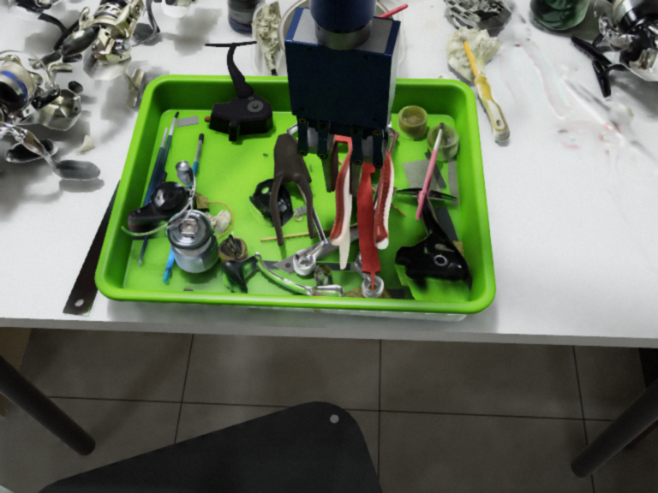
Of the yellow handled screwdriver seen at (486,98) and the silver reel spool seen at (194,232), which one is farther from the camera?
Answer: The yellow handled screwdriver is the farther one.
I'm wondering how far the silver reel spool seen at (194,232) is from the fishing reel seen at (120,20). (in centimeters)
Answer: About 27.4 cm, straight-line.
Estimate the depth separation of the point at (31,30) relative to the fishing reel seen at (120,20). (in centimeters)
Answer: It's 14.3 cm farther away.
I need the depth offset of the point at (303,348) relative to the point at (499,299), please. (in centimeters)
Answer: 77.7 cm more distance.
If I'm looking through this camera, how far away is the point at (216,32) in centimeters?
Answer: I'd estimate 88.7 cm.
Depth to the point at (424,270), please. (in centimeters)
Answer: The point at (424,270) sits about 65.6 cm away.
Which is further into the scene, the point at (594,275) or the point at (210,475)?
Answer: The point at (210,475) lies farther out.
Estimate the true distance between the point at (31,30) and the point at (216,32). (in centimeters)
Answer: Roughly 24.4 cm in a straight line.
